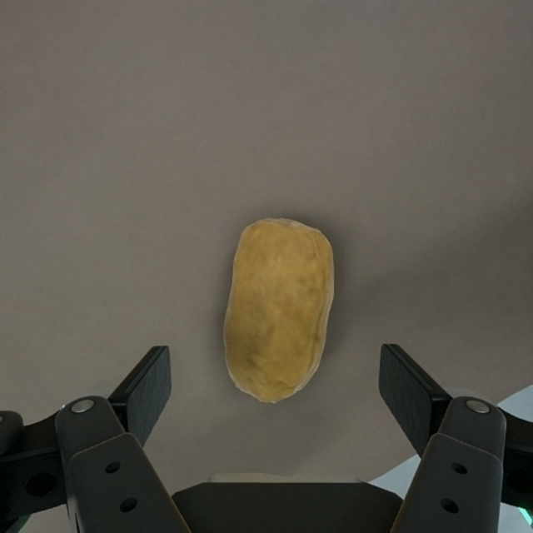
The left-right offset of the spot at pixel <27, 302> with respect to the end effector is 13.0 centimeters to the left.
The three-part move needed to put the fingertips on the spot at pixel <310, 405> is 2.3 centimeters to the right, 5.2 centimeters down and 3.9 centimeters forward.
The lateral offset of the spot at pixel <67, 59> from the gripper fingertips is 8.7 centimeters to the left.
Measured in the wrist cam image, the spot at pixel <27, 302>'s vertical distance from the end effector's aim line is 1.5 centimeters up.
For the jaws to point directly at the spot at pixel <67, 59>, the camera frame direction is up.
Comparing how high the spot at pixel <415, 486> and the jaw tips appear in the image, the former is lower.
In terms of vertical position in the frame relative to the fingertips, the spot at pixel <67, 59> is further up.
